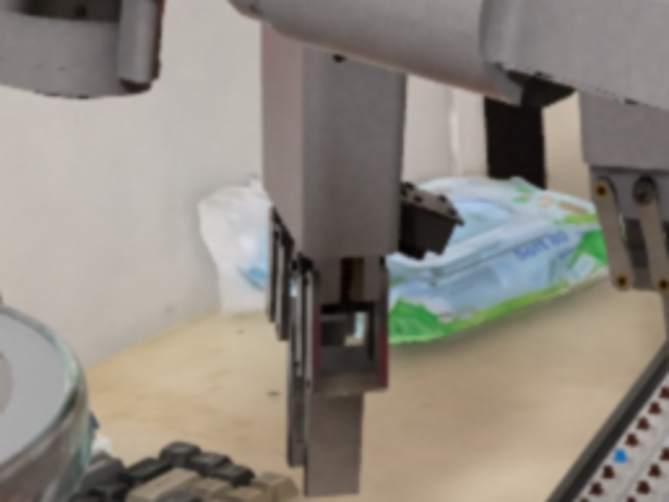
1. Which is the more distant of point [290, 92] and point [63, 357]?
Point [290, 92] is deeper.
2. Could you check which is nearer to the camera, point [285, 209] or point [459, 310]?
Point [285, 209] is in front.
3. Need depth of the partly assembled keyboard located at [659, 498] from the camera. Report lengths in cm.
Its depth is about 231 cm.
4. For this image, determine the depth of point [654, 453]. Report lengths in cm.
About 236 cm from the camera.
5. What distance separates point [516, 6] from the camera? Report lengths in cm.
The depth is 163 cm.
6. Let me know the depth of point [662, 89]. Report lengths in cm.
Roughly 158 cm.
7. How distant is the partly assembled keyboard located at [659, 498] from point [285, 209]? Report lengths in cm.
Roughly 26 cm in a straight line.
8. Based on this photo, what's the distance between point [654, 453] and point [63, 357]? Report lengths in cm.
My estimate is 61 cm.
